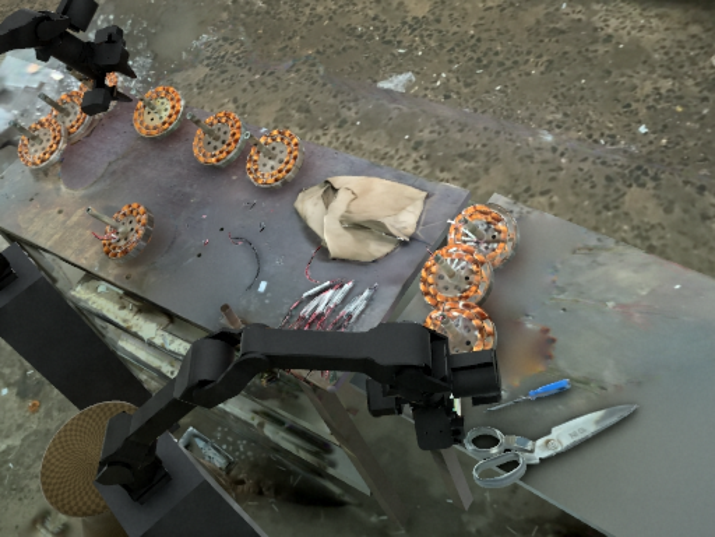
- How far is the steel shears @ (548, 442) from where the picture was taken?
- about 1.24 meters
- From this vantage point, how far off is the motor stator @ (159, 102)?
- about 1.87 meters
- please estimate depth for the beige rag @ (373, 230)
- about 1.52 meters
- distance from camera to pixel (548, 327)?
- about 1.37 meters
- Depth of pixel (701, 221) from the viewer?
- about 2.48 meters
- Which has the larger depth value, pixel (517, 411) or pixel (377, 165)?
- pixel (377, 165)
- How do pixel (578, 418) and pixel (370, 200) compare, which is closer to the camera?
- pixel (578, 418)
- What's the camera depth reading for pixel (67, 259)?
- about 1.71 meters
